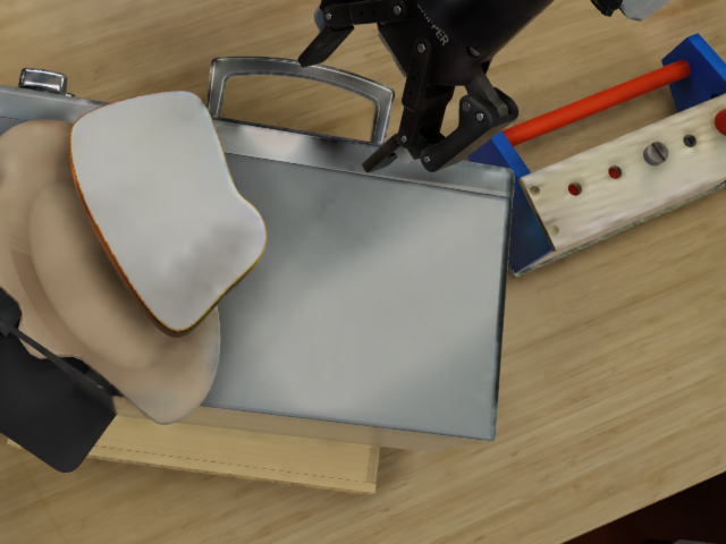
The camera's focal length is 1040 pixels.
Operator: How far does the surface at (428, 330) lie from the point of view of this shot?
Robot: approximately 721 millimeters
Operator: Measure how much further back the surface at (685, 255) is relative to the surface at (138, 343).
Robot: approximately 365 millimeters
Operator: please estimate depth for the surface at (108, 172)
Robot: approximately 658 millimeters
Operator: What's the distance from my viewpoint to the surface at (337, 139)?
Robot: approximately 742 millimeters
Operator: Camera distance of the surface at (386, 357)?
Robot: approximately 712 millimeters
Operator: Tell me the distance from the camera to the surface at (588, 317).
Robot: approximately 1006 millimeters
